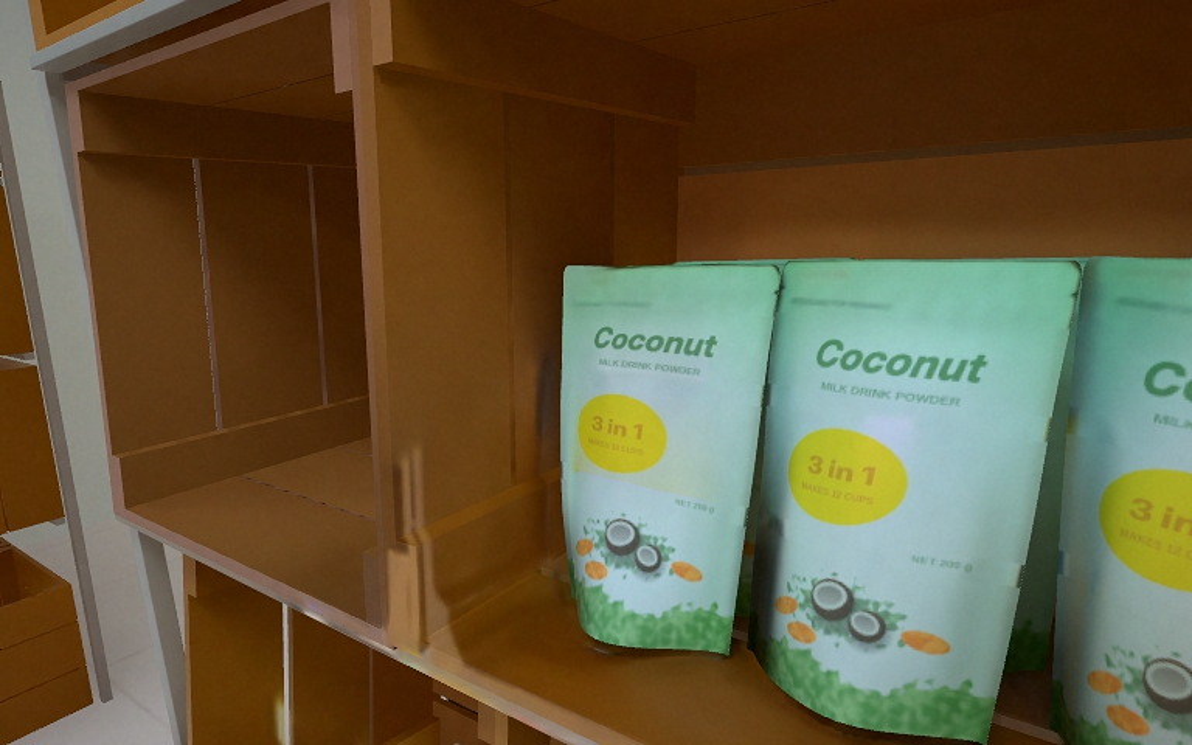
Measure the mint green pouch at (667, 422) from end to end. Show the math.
True size ≈ 22.8 cm
Edge pixels: (661, 648), (672, 267)
Size in the image = √((672 - 661)² + (648 - 267)²) = 381 px
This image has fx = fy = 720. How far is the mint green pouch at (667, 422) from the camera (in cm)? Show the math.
Depth = focal length × true size / size in the image = 720 × 22.8 / 381 = 43.1 cm
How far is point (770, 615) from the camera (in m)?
0.401
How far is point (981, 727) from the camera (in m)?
0.340
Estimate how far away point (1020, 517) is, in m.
0.328
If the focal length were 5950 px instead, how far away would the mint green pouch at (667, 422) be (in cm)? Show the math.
Depth = focal length × true size / size in the image = 5950 × 22.8 / 381 = 356.1 cm
